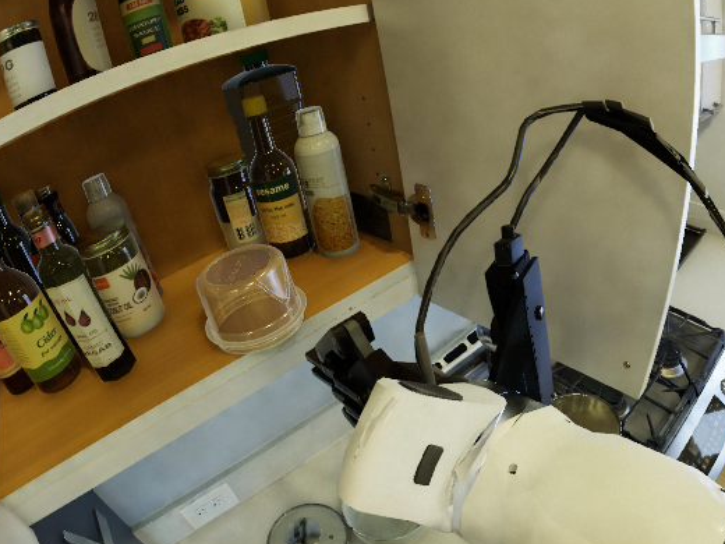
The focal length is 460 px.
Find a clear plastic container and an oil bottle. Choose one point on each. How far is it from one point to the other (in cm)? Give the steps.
Clear plastic container: at (237, 321), depth ≈ 44.3 cm
Oil bottle: at (278, 180), depth ≈ 54.8 cm
Gap across the image ≈ 17.5 cm
Depth gap = 54.8 − 44.3 = 10.5 cm
Total distance = √(gap across the image² + depth gap²) = √(17.5² + 10.5²) = 20.4 cm
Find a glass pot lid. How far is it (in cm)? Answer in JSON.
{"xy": [321, 533], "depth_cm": 83.0}
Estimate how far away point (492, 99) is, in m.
0.348
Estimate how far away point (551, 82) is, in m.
0.298
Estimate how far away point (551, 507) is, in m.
0.168
